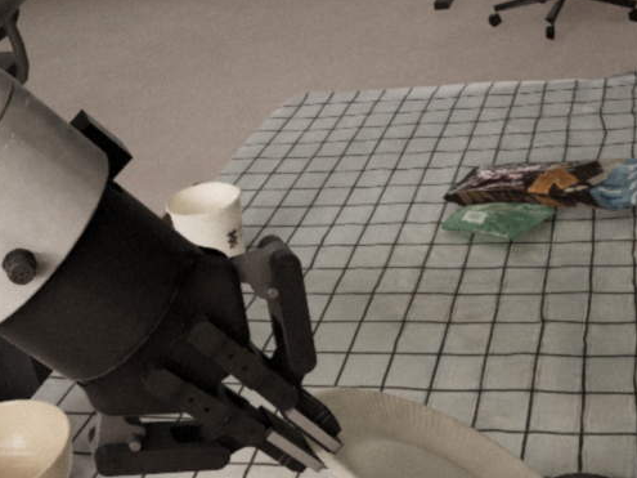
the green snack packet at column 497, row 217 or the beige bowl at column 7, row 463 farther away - The green snack packet
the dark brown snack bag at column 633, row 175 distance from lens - 96 centimetres
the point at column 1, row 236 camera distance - 34 centimetres
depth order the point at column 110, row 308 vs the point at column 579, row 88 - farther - The point at column 579, row 88
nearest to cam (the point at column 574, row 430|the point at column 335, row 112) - The point at column 574, row 430
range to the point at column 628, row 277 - 85 centimetres
